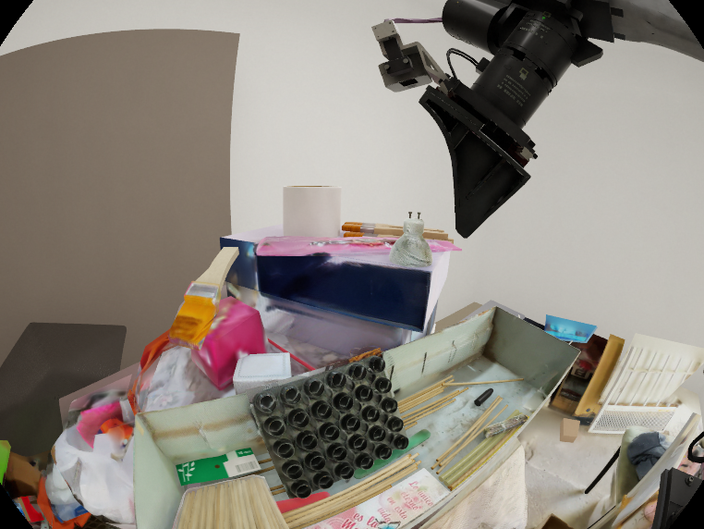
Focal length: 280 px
Depth estimate for the black rack at pixel (x=358, y=396), please. Reply in plain English.
Answer:
Seen from the camera, the black rack at pixel (x=358, y=396) lies at a depth of 0.239 meters.
how far past the orange paint brush at pixel (x=191, y=313) is the small paint brush at pixel (x=350, y=227), depth-wise
Reply in plain English.
Answer:
Taking the orange paint brush at pixel (x=191, y=313) as the reference, the small paint brush at pixel (x=350, y=227) is farther away by 0.151 meters.
Of the spot at (x=410, y=420) and the spot at (x=461, y=346), which one is farther from the camera? Reply in plain English.
Answer:
Of the spot at (x=461, y=346) and the spot at (x=410, y=420), the one farther from the camera is the spot at (x=461, y=346).
Estimate the real-world distance between the grey green tray at pixel (x=489, y=333) and the orange paint brush at pixel (x=191, y=313). Reply in plain English.
Answer:
From the grey green tray at pixel (x=489, y=333) to the orange paint brush at pixel (x=191, y=313) it is 0.400 meters.
What is the true 3D distance from the spot at (x=461, y=346) to the spot at (x=316, y=334)? Reply in plain English.
Answer:
As the crow flies, the spot at (x=461, y=346) to the spot at (x=316, y=334) is 0.196 meters.
What distance is the grey green tray at pixel (x=489, y=333) from the camera at? Reply in plain English.
Answer:
The depth of the grey green tray at pixel (x=489, y=333) is 0.393 meters.
how far away is the spot at (x=501, y=116) from the camera in this shot
Reply in plain English.
Answer:
The distance from the camera to the spot at (x=501, y=116) is 0.172 meters.
